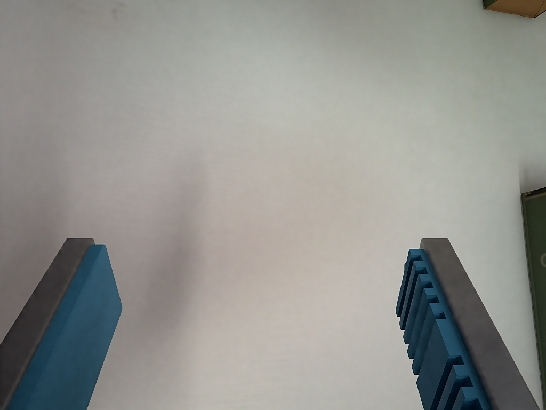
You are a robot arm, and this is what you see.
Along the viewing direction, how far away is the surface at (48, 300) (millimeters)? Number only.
87
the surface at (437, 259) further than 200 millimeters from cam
no
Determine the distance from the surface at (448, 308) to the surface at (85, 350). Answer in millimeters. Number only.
72
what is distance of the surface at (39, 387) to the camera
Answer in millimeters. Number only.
73
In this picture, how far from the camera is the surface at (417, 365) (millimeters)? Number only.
96
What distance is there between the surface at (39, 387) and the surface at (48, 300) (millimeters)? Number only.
18
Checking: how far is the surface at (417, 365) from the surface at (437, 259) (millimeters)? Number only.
23
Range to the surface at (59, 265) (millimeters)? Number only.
95
